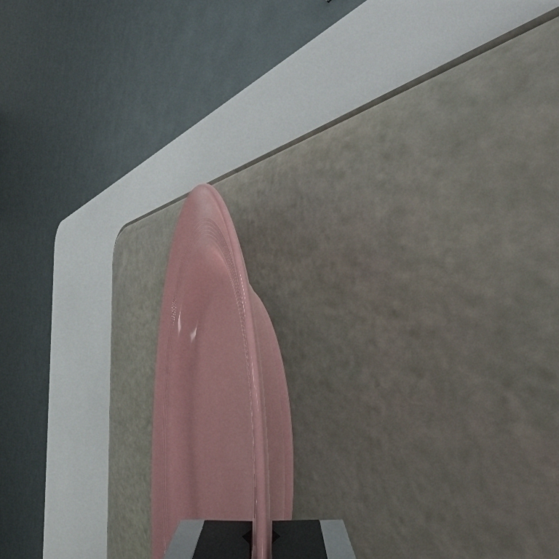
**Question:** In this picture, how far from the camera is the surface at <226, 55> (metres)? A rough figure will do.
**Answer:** approximately 1.59 metres

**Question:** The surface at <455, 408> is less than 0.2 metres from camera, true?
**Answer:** yep

